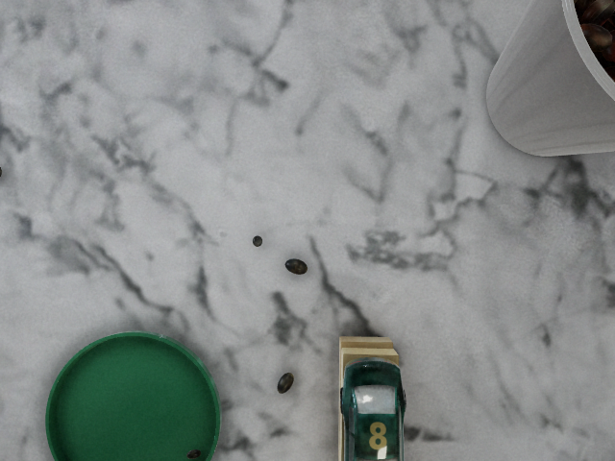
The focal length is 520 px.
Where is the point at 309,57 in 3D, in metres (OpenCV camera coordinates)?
(0.001, -0.089, 0.268)

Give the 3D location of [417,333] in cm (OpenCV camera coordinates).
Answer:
(5.6, 5.2, 26.3)

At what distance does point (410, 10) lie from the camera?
26.8cm

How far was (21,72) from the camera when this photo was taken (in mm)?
271

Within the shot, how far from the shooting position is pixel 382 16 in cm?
26.8

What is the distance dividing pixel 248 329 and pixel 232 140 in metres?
0.097

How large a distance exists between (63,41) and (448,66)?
7.83 inches

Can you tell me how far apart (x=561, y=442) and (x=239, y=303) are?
0.576 feet

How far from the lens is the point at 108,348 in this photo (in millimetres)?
264

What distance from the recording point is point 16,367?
267 millimetres

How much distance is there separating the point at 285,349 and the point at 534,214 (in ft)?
0.470

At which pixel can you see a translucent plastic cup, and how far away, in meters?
(571, 105), 0.174 meters

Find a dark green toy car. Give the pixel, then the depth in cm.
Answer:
[366,413], 21.5 cm

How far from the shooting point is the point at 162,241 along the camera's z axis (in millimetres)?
267

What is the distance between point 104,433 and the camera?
0.262m

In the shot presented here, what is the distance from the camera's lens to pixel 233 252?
10.49 inches
